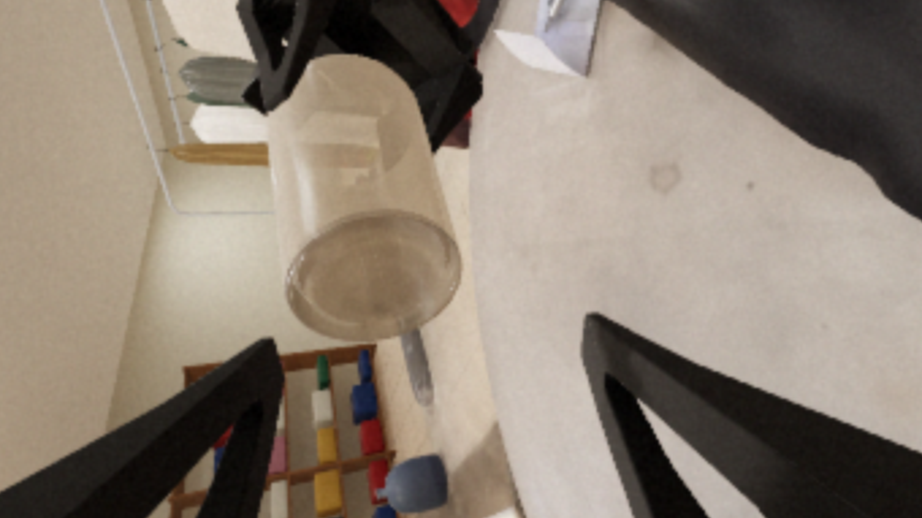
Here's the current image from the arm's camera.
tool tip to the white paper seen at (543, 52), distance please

30.3 centimeters.

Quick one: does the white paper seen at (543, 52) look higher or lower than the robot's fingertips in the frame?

Higher.

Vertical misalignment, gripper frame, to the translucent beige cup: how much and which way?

Up by 3.5 centimeters.

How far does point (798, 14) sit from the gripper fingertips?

17.5 centimeters.

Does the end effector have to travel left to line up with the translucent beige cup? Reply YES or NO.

YES.

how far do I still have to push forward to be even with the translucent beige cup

4.1 centimeters.

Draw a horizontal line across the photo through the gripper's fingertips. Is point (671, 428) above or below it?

Below.

